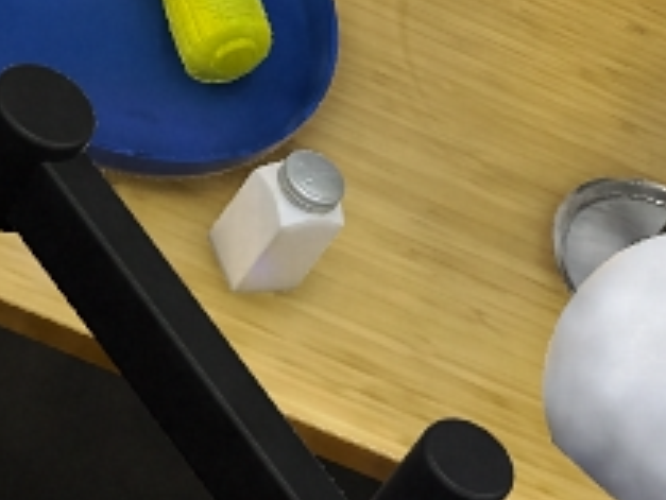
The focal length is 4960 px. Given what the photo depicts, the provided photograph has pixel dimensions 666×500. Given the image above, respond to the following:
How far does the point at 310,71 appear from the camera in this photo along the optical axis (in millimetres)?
2347

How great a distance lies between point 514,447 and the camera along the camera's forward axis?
7.415ft

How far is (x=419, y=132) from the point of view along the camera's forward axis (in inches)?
93.15

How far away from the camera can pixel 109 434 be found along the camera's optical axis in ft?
10.947

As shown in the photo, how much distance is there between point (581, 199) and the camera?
2384mm

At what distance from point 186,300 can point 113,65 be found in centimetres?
58.3

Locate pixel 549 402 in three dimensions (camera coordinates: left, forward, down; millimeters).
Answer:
(-81, 1847, 57)

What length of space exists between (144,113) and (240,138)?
0.049m

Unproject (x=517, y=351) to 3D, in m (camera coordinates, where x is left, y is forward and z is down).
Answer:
(-0.086, 2.301, 0.047)

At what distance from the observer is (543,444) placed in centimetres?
227.0

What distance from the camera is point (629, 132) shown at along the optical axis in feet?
7.996

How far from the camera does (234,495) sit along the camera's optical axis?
170.4cm

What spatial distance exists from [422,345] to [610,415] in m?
0.460

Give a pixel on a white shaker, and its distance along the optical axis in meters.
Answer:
(250, 230), 2.224 meters
